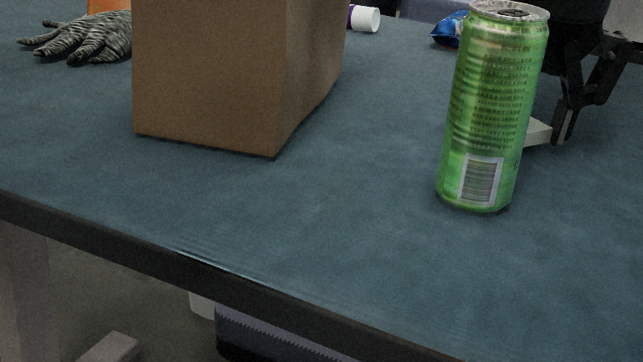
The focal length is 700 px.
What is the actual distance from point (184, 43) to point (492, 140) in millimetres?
242

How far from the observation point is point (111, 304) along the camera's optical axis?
157.7 centimetres

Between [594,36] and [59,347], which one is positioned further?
[59,347]

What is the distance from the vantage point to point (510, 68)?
1.519 ft

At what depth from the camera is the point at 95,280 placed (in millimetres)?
1653

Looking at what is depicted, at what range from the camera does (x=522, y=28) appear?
45.4 centimetres

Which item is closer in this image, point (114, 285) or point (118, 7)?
point (118, 7)

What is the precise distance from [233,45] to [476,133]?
0.19m

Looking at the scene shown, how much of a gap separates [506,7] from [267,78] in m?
0.18

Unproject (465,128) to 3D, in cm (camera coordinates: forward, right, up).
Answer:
(49.1, 10.0, 3.7)

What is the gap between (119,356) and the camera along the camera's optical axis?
138.5cm

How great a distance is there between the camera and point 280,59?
0.52 m

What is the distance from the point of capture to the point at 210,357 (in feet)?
4.75

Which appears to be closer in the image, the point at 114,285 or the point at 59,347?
the point at 59,347

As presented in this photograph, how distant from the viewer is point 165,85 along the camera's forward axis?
22.09 inches

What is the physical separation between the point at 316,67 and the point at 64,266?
126.0cm

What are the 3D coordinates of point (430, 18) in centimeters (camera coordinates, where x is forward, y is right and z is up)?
(118.3, 18.4, 27.4)
